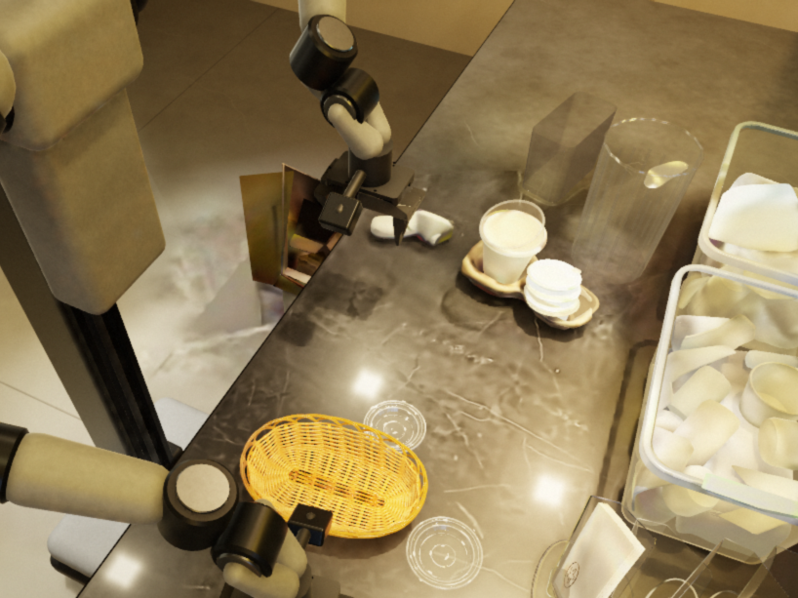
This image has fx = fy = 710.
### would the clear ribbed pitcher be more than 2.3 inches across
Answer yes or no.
Yes.

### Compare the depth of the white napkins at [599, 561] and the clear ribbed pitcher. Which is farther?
The clear ribbed pitcher.

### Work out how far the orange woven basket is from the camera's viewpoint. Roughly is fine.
36 inches.

